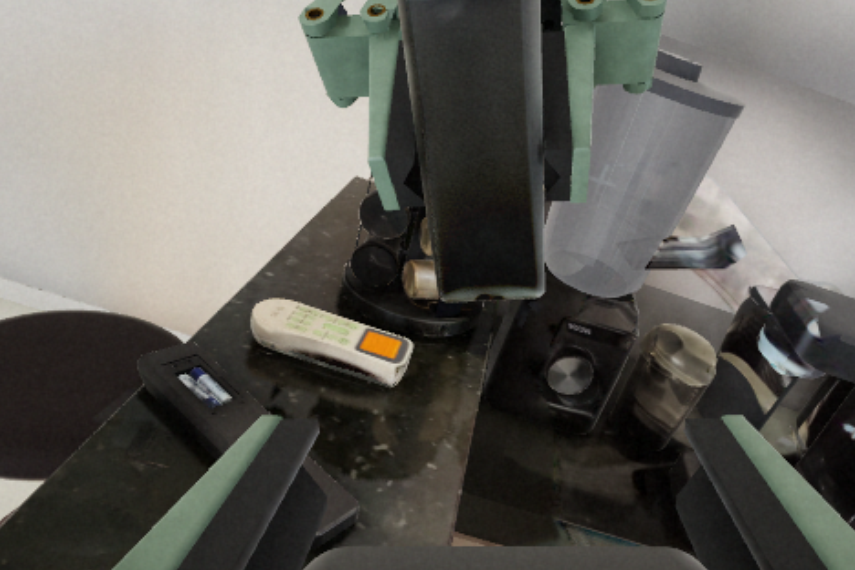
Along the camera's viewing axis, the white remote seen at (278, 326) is 0.55 m out.
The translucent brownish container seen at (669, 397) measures 0.10 m across.
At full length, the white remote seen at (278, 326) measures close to 0.14 m.
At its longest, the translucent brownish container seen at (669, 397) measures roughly 0.18 m.
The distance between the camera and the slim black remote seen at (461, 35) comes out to 0.15 m.
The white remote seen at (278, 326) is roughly 0.05 m across.
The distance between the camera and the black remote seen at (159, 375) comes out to 0.47 m.
